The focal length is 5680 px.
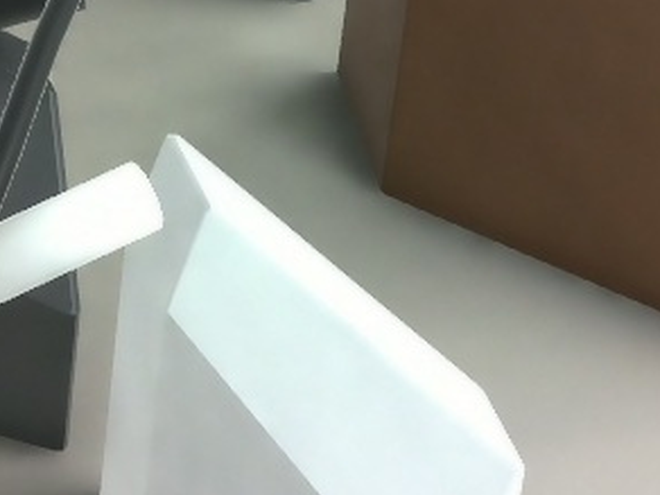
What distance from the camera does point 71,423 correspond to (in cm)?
88.9

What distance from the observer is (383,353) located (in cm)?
80.2

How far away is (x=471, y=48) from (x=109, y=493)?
0.101 m

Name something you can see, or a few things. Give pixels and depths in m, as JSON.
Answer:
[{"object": "white angular box", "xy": [249, 407], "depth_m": 0.805}]

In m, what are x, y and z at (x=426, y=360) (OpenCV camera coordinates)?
(0.014, 0.016, 0.809)

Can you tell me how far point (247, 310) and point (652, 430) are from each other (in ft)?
0.376

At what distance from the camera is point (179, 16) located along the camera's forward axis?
0.963 meters

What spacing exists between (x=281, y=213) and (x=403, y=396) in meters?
0.134

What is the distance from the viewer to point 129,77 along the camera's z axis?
3.119ft

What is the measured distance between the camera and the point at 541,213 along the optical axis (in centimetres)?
92.0

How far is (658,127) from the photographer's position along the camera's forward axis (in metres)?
0.896

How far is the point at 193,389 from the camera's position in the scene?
32.02 inches

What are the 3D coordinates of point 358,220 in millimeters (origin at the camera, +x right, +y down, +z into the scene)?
(5, -4, 930)

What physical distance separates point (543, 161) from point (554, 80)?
1.7 cm

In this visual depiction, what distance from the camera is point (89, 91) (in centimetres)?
94.7
